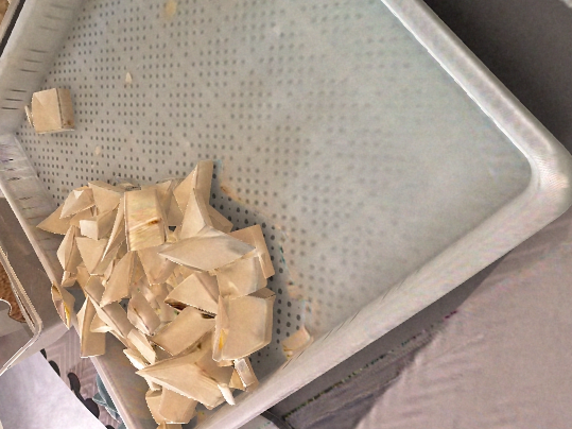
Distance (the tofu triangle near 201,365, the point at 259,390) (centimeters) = 6.0
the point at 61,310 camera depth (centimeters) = 47.4
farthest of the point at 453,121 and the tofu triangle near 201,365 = tofu triangle near 201,365
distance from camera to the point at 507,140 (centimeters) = 29.5
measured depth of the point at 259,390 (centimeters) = 37.8
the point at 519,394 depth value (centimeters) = 32.5
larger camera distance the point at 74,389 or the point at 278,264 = point at 74,389
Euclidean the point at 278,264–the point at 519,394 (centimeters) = 19.7
